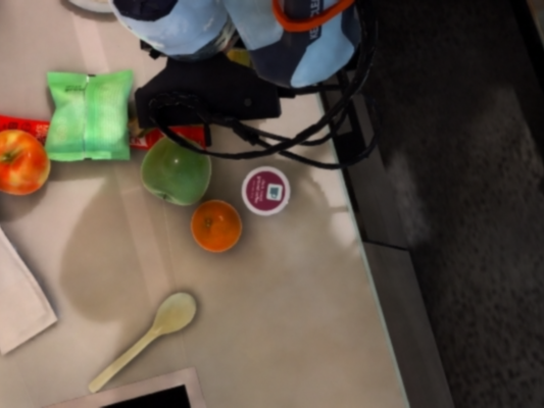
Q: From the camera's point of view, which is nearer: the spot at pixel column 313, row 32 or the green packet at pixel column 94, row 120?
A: The spot at pixel column 313, row 32
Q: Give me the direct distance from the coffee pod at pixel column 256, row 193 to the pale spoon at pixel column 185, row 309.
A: Approx. 0.15 metres
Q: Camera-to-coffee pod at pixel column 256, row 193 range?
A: Approx. 1.55 metres
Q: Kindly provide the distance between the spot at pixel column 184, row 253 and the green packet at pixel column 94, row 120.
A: Approx. 0.17 metres
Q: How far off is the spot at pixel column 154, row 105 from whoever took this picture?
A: Approx. 1.40 metres
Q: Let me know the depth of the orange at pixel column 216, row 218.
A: Approx. 1.56 metres
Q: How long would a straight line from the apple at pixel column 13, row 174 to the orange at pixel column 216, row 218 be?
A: Approx. 0.22 metres
